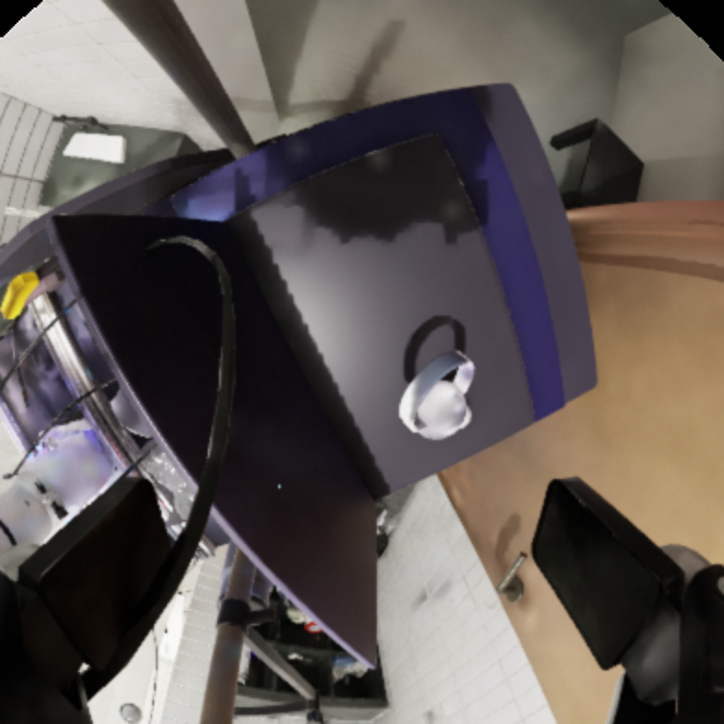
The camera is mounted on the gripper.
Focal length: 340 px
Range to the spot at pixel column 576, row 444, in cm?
roughly 62.4 cm

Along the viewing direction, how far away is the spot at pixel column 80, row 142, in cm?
roughly 67.0 cm

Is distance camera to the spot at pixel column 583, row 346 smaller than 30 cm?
nope

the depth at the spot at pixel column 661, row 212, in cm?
roughly 52.2 cm

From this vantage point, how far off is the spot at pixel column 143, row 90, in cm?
roughly 47.2 cm

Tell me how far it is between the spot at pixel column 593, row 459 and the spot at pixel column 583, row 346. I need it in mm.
roughly 228 mm

